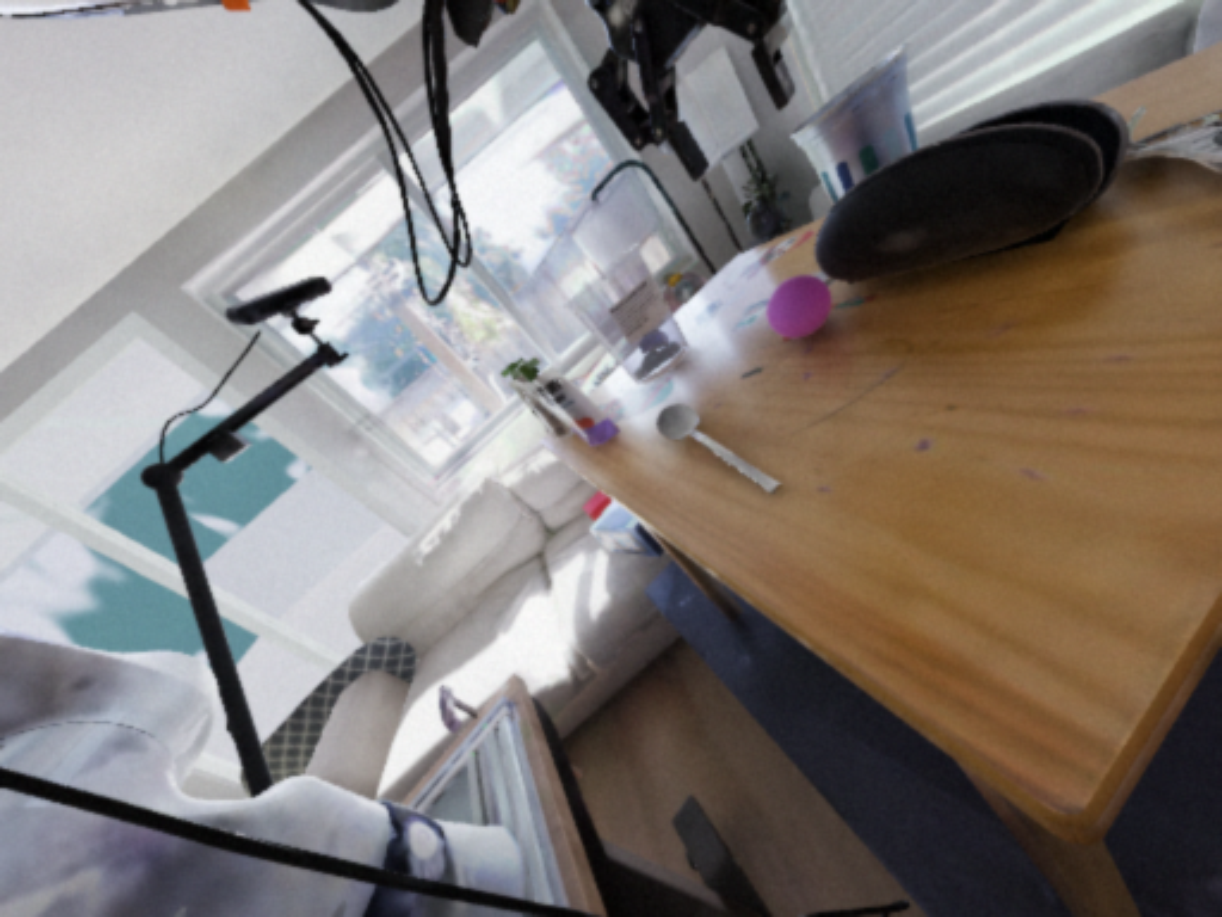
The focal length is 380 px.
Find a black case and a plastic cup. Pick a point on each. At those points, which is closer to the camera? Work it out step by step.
Black case: pixel (1065, 156), depth ~ 19.5 cm
Plastic cup: pixel (640, 330), depth ~ 45.1 cm
Compare the depths: 19.5 < 45.1
Closer: black case
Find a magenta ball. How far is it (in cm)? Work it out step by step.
Position in the image: (807, 292)
Opposite edges: (798, 275), (798, 336)
Size in pixels = 336 - 275 = 61 px
Actual size ~ 4.7 cm
Depth = focal length * actual size / size in pixels = 380 * 4.7 / 61 = 29.3 cm
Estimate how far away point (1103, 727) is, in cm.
9.5
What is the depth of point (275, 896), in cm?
24.4
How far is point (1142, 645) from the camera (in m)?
0.10
